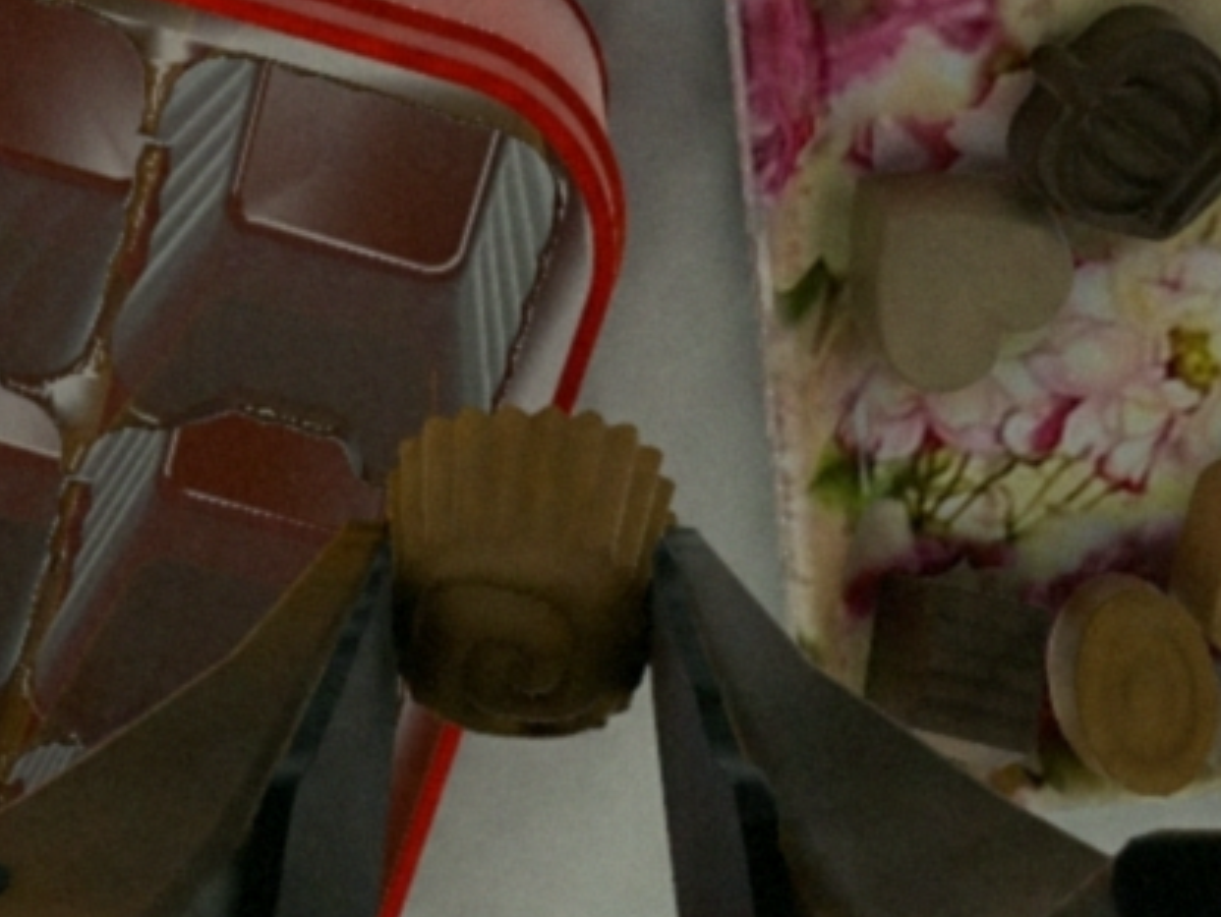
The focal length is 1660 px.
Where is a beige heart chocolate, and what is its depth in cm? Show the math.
Pixel: (930, 249)
Edge pixels: (850, 283), (1073, 283)
Apparent size = 1073 - 850 = 223 px
Actual size ≈ 2.8 cm
Distance from the camera = focal length × actual size / apparent size = 1660 × 2.8 / 223 = 20.8 cm
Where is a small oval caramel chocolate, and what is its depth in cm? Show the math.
Pixel: (1145, 691)
Edge pixels: (1132, 574), (1132, 790)
Apparent size = 790 - 574 = 216 px
Actual size ≈ 2.8 cm
Distance from the camera = focal length × actual size / apparent size = 1660 × 2.8 / 216 = 21.5 cm
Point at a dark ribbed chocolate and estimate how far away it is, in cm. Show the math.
Pixel: (977, 682)
Edge pixels: (867, 658), (1041, 687)
Apparent size = √((1041 - 867)² + (687 - 658)²) = 176 px
Actual size ≈ 2.3 cm
Distance from the camera = focal length × actual size / apparent size = 1660 × 2.3 / 176 = 21.7 cm
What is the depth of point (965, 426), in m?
0.229
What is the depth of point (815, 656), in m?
0.226
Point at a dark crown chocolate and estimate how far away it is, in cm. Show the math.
Pixel: (1110, 116)
Edge pixels: (1048, 44), (1210, 206)
Apparent size = √((1210 - 1048)² + (206 - 44)²) = 229 px
Actual size ≈ 2.8 cm
Distance from the camera = focal length × actual size / apparent size = 1660 × 2.8 / 229 = 20.3 cm
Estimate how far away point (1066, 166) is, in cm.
20.3
